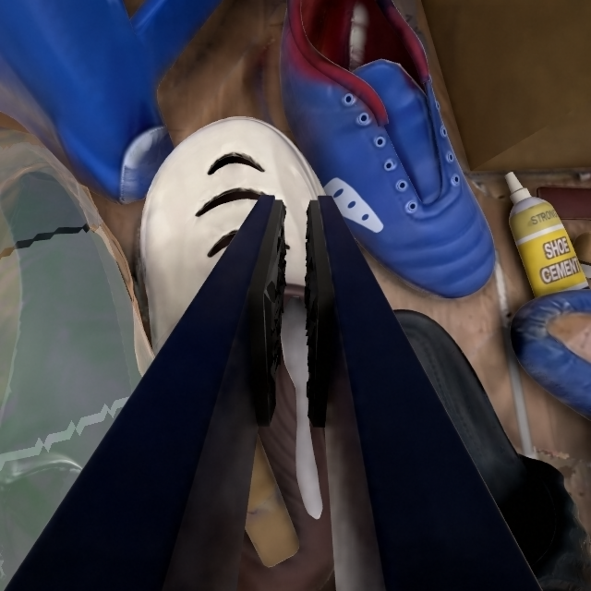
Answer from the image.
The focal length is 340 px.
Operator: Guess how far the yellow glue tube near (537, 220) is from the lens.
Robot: 23.4 cm
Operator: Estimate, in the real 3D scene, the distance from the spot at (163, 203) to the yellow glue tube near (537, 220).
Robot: 24.5 cm
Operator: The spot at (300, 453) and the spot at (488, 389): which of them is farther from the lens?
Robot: The spot at (488, 389)
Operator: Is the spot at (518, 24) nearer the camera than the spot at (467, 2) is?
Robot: Yes
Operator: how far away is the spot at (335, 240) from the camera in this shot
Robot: 5.8 cm
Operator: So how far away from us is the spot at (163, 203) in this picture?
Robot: 18.3 cm
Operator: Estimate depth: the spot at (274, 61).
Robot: 27.9 cm
